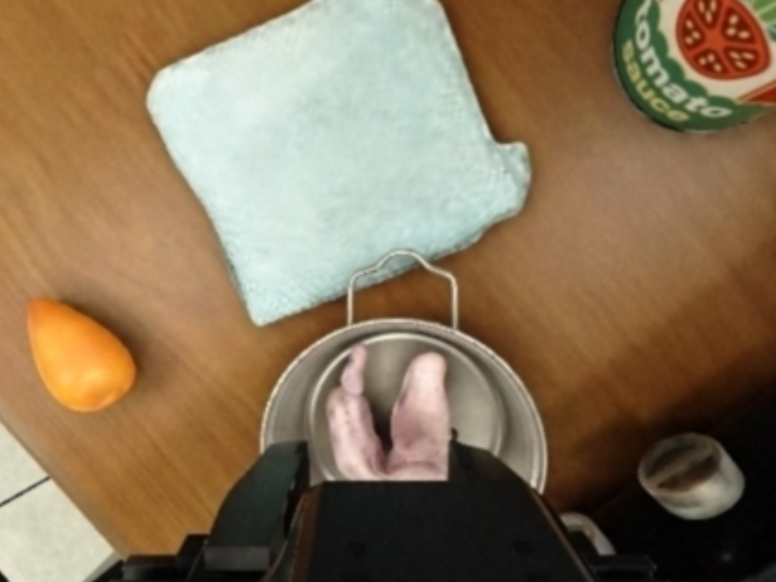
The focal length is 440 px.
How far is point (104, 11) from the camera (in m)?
0.176
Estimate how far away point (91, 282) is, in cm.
19.6
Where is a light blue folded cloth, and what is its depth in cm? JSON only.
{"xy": [292, 174], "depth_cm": 16.8}
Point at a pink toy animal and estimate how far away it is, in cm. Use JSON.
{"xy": [354, 430], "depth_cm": 17.0}
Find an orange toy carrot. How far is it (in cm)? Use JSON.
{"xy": [98, 372], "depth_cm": 17.1}
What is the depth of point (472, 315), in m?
0.176
